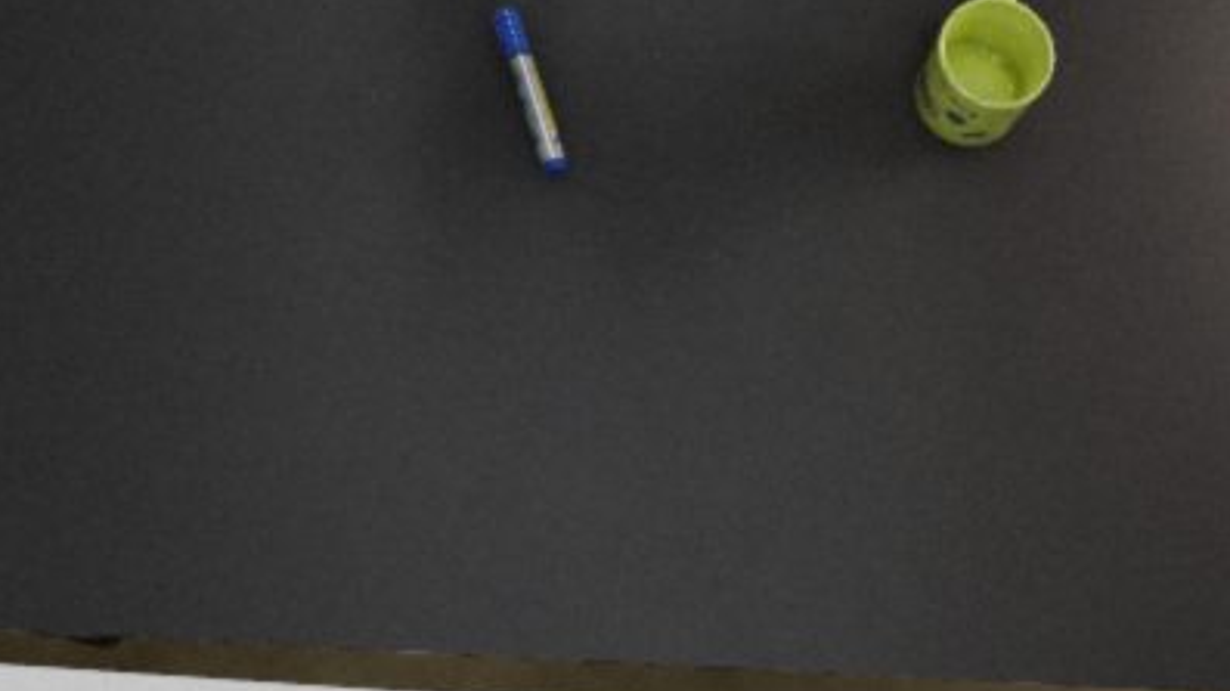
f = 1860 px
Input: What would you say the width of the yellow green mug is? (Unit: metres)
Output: Approx. 0.09 m
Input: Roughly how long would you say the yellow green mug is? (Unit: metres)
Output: Approx. 0.12 m
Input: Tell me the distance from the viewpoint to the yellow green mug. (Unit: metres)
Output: Approx. 1.44 m
